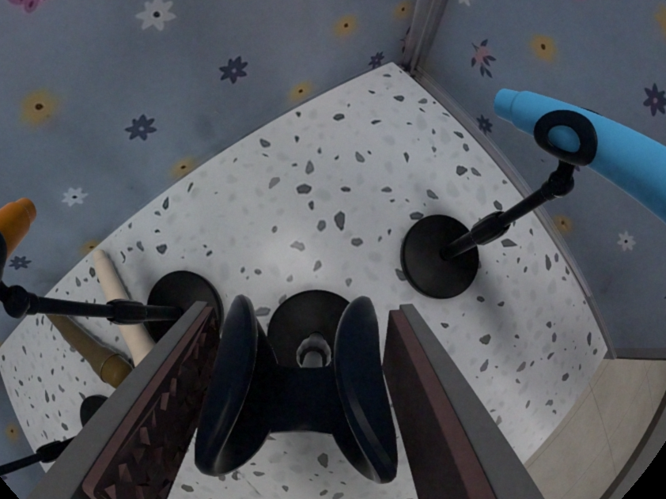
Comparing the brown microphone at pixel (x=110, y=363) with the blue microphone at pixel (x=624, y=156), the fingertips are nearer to the blue microphone.
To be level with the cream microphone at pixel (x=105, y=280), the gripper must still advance 8.9in.
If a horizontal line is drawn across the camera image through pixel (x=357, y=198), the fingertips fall below it.
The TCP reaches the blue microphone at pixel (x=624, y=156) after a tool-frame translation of 6.0in to the right, 2.3in up and 0.8in forward.
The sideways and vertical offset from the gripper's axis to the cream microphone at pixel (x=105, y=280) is 11.6in to the left and 3.9in down.
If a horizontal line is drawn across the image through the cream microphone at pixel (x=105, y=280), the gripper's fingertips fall below it.
